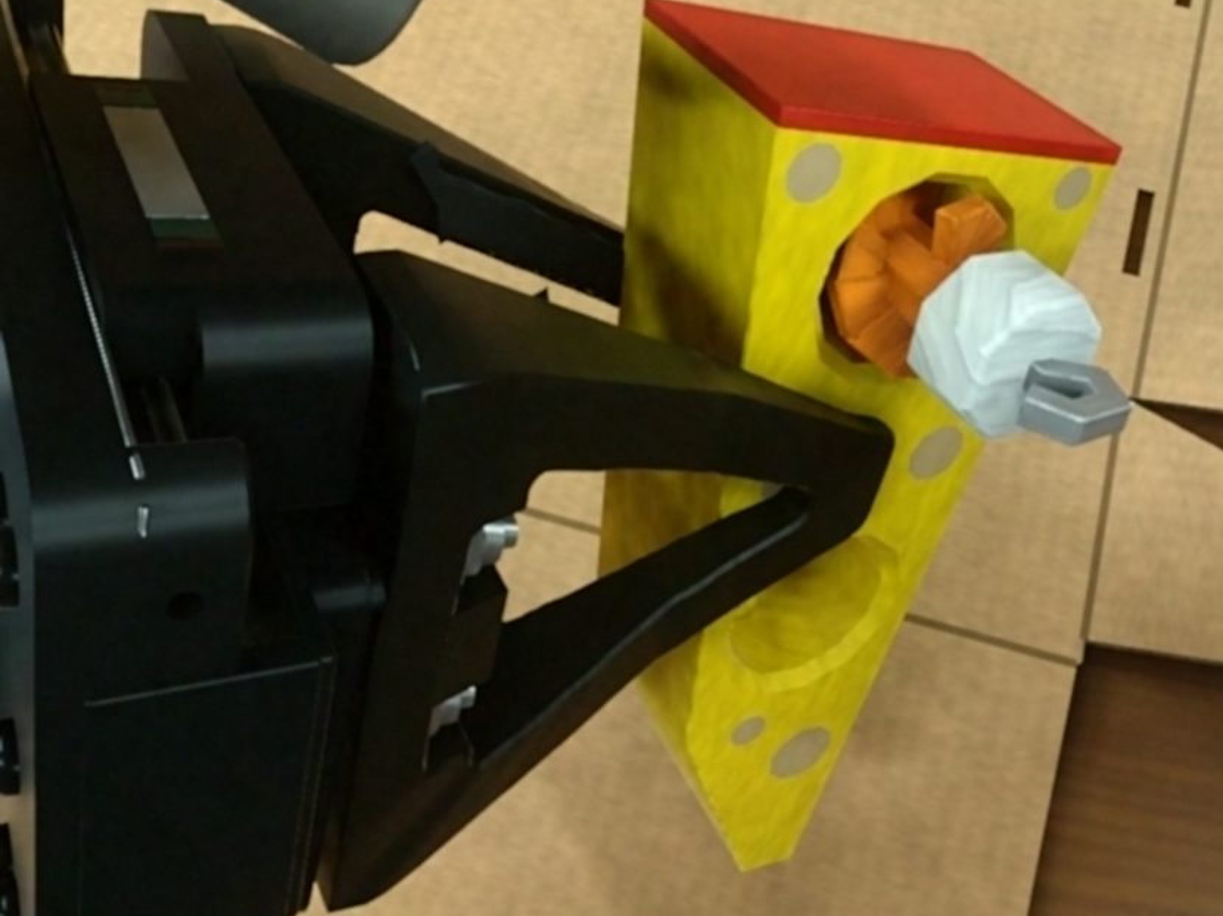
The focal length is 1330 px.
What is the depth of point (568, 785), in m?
0.270
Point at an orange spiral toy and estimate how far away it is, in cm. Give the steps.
Pixel: (899, 298)
Edges: (931, 392), (1045, 266)
Size in the image = sqrt((1045 - 931)^2 + (392 - 266)^2) = 170 px
Real size ≈ 1.9 cm
Distance = focal length * real size / size in the image = 1330 * 1.9 / 170 = 14.9 cm
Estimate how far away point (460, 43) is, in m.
0.343
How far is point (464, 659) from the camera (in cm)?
12.7
